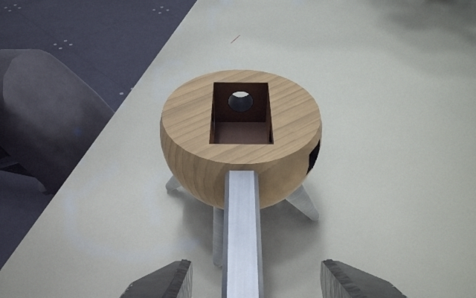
Lateral shift needed to align the end effector with pixel [221, 124]? Tell me briefly. 1.0 centimetres to the left, roughly.
Which one's nearer to the gripper jaws — the wooden belly seen at [262, 165] or pixel [428, 256]? Tell me briefly. The answer is the wooden belly seen at [262, 165].
side-to-side offset of pixel [463, 162] from fingertips
Tell me briefly. I'd say 9.0 centimetres to the right.
